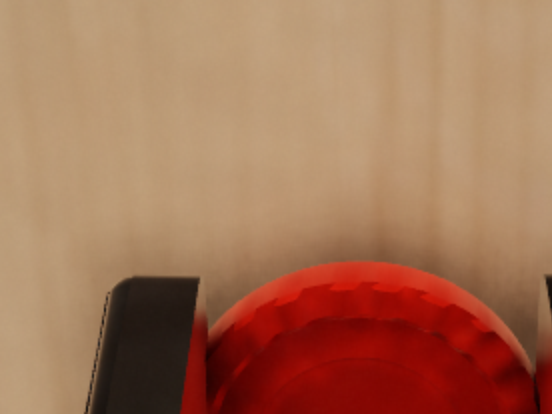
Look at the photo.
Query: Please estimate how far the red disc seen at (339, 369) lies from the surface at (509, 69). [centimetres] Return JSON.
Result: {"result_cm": 3}
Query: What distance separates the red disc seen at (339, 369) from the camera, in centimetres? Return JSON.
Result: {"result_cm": 14}
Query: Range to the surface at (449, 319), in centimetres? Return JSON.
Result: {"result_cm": 14}
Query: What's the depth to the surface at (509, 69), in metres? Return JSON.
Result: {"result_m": 0.15}
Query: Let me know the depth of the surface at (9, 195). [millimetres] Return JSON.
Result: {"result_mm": 159}
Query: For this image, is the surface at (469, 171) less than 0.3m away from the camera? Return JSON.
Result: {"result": true}
